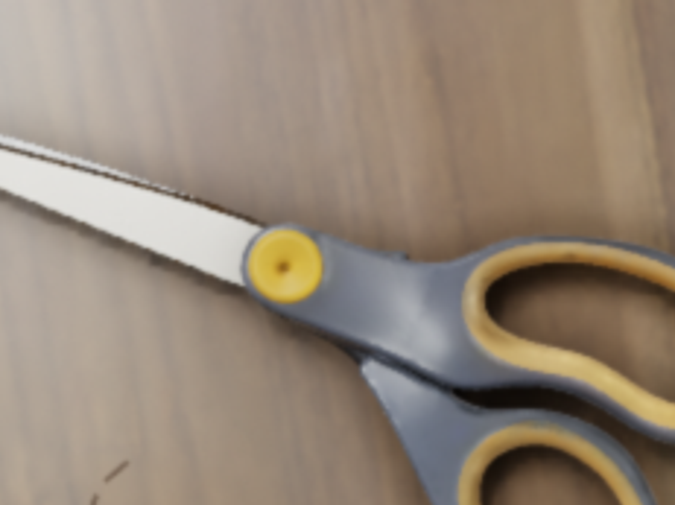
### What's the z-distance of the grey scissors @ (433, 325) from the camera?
51.5 cm

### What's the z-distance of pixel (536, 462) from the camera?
52.5 cm

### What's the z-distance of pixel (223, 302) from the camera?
53.3 cm

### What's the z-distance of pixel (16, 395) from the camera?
53.2 cm

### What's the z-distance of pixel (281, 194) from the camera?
53.5 cm

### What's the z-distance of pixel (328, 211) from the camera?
53.4 cm

